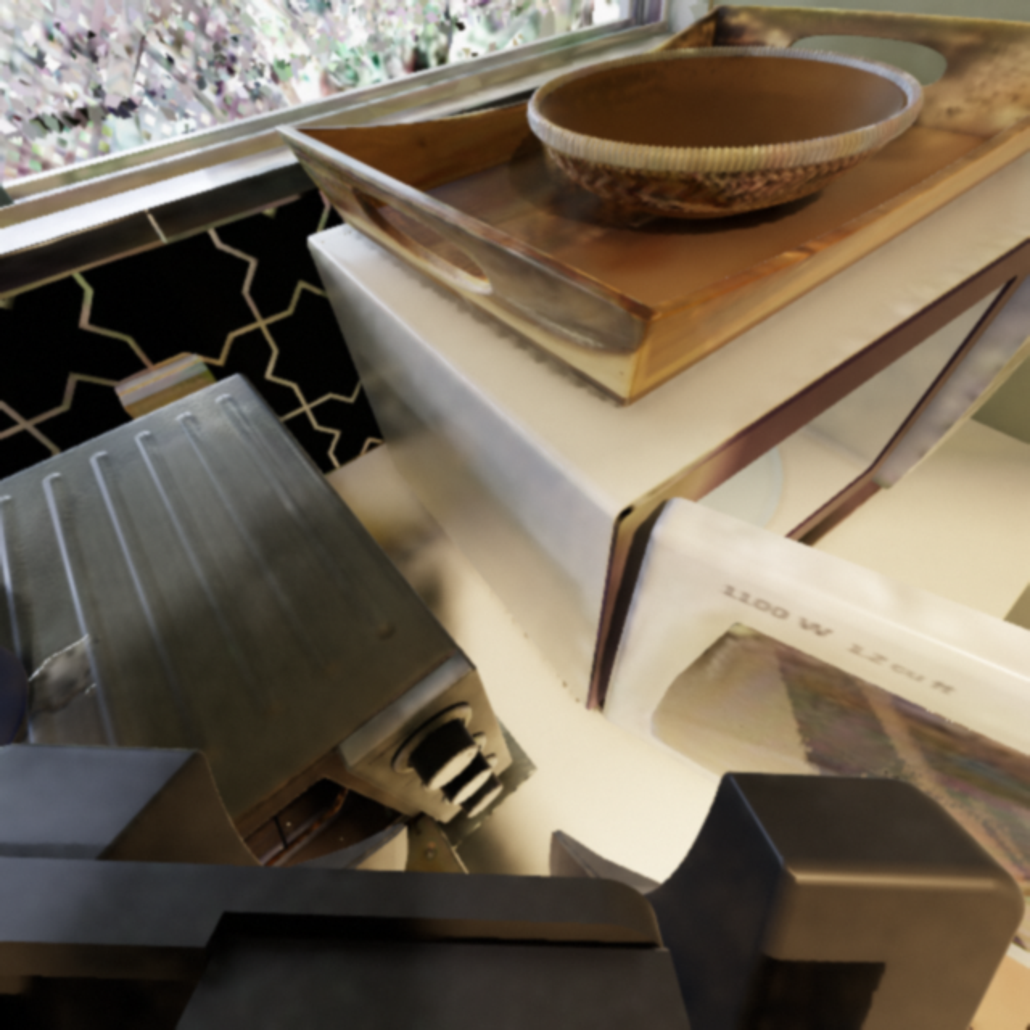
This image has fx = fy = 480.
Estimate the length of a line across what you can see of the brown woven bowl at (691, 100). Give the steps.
Physical size ≈ 21.0 cm
Edge pixels: (544, 143), (915, 118)
Size in the image = sqrt((915 - 544)^2 + (143 - 118)^2) = 372 px
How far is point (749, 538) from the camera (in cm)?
19.0
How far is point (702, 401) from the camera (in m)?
0.240
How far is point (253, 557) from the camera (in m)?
0.265
